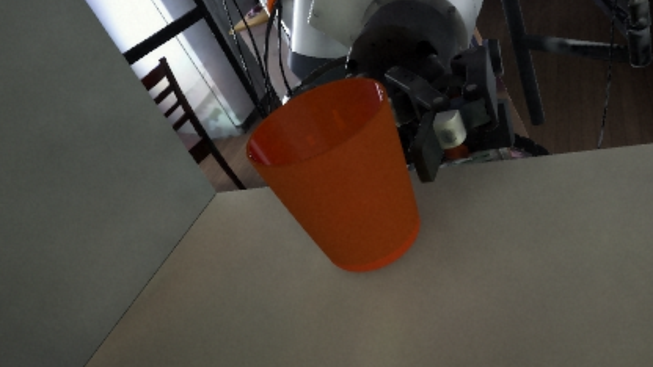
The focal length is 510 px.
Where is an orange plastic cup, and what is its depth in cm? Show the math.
Pixel: (319, 148)
Edges: (296, 97), (409, 247)
Apparent size = √((409 − 296)² + (247 − 97)²) = 188 px
Real size ≈ 10.3 cm
Distance = focal length × real size ÷ apparent size = 510 × 10.3 ÷ 188 = 27.9 cm
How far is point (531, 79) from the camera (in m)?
1.176
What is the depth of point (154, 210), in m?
0.367
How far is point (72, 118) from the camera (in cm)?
32.2
